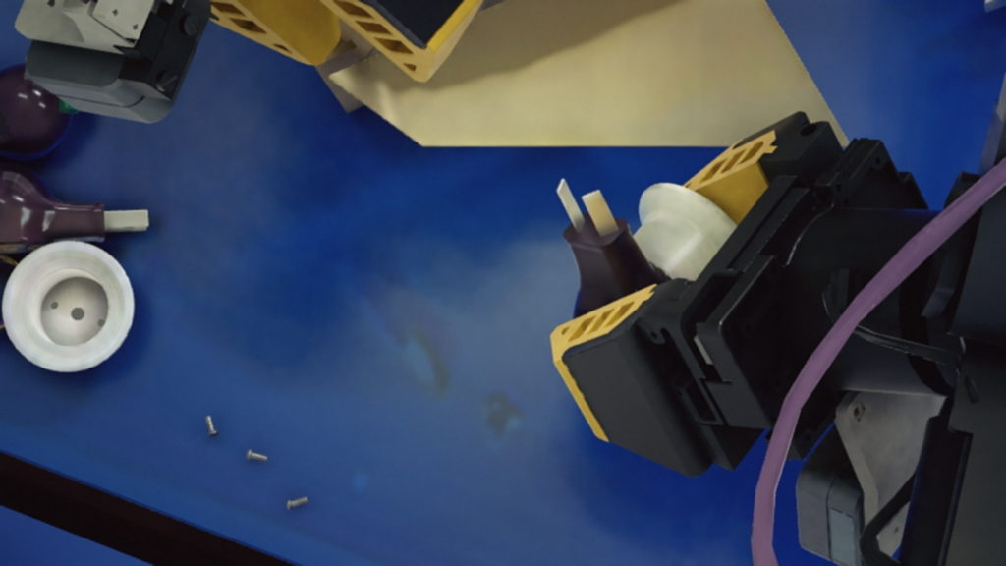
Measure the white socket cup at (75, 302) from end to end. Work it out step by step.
Actual size ≈ 4.9 cm
Opposite edges: (8, 336), (127, 276)
Size in pixels = sqrt((127 - 8)^2 + (336 - 276)^2) = 133 px
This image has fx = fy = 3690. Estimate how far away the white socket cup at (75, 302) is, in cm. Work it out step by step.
Distance = focal length * actual size / size in pixels = 3690 * 4.9 / 133 = 135.9 cm
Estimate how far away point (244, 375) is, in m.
1.38
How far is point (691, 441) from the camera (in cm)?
116.1
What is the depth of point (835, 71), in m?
1.39
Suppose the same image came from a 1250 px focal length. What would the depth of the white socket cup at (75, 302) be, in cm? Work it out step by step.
Distance = focal length * actual size / size in pixels = 1250 * 4.9 / 133 = 46.1 cm
